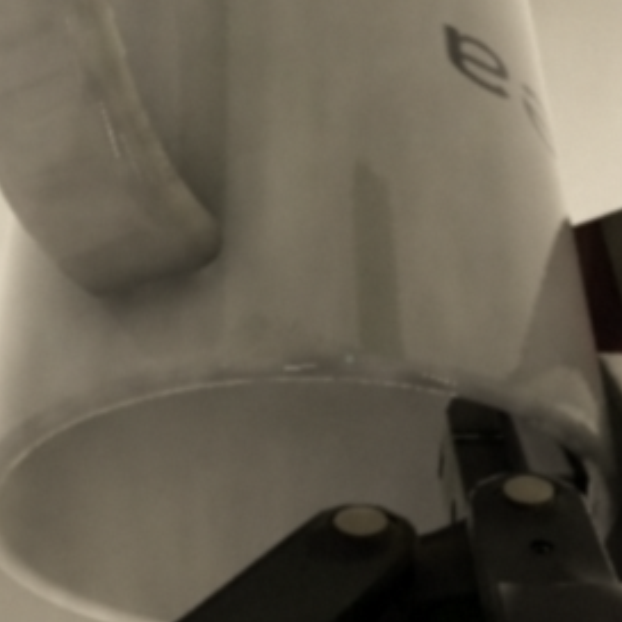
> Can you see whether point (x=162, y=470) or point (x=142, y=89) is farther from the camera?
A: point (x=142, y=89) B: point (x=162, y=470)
B
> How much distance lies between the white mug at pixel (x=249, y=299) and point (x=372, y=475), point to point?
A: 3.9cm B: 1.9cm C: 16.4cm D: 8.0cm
D
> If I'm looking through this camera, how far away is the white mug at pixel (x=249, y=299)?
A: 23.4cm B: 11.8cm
B
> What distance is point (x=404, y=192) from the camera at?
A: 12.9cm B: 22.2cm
A
